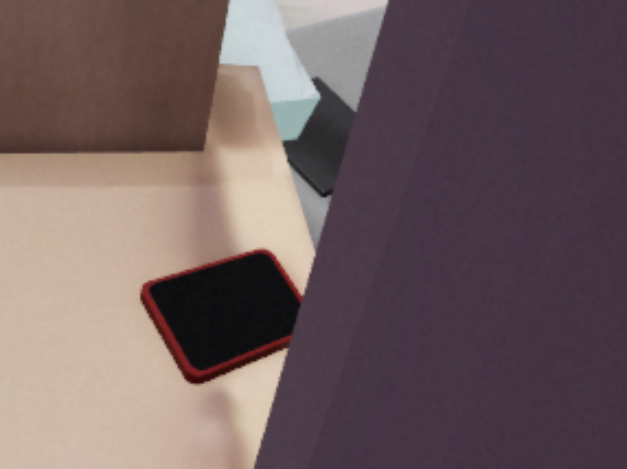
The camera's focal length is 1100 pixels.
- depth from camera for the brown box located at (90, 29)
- 29.3 inches
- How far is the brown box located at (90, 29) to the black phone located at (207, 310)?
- 7.8 inches
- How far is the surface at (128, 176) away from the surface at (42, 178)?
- 2.3 inches
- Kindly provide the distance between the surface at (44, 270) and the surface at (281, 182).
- 7.7 inches
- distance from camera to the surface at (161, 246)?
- 30.4 inches
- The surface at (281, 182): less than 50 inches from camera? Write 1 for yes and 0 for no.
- 1
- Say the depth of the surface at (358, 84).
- 62.4 inches
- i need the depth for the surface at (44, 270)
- 28.9 inches
